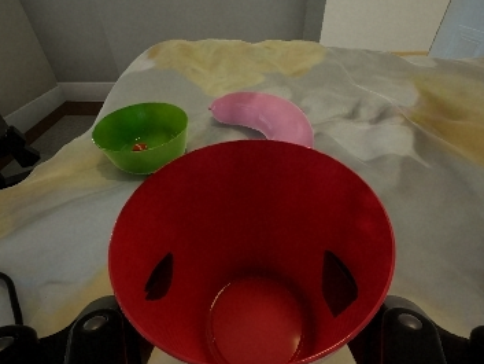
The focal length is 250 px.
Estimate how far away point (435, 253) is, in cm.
25.4
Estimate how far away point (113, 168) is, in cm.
33.0
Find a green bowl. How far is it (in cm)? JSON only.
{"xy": [135, 129], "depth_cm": 38.0}
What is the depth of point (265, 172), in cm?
11.0
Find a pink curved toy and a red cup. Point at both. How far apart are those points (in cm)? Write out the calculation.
Pink curved toy: at (288, 121), depth: about 29.3 cm
Red cup: at (243, 315), depth: about 12.8 cm
Difference in the image plane: about 14.7 cm
Depth difference = 29.3 - 12.8 = 16.5 cm
Distance = sqrt(difference in the image plane^2 + depth difference^2) = sqrt(14.7^2 + 16.5^2) = 22.1 cm
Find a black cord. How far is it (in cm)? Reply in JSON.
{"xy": [2, 276], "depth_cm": 20.5}
